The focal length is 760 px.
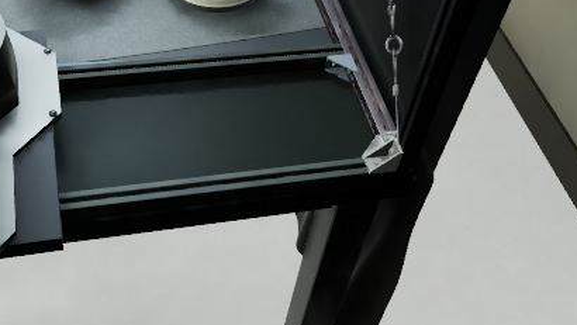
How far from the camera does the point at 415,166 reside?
0.79 m

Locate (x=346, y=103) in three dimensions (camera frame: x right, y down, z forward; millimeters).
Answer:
(63, -65, 834)

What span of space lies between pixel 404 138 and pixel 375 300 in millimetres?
332

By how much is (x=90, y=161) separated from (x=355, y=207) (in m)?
0.29

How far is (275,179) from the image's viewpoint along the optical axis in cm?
73.1

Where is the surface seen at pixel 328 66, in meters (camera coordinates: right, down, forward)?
(0.045, -0.108, 0.858)

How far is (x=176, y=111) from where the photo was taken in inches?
31.29

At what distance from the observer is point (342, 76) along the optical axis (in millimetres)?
855

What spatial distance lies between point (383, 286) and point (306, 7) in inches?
14.02

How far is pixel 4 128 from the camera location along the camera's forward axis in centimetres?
69.7

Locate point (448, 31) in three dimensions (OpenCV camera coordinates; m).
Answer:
(0.128, -0.106, 0.619)

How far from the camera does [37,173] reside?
2.220ft

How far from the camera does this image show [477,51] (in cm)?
63.0

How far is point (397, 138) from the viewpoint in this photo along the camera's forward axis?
739 mm

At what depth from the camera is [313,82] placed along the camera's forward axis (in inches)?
33.38
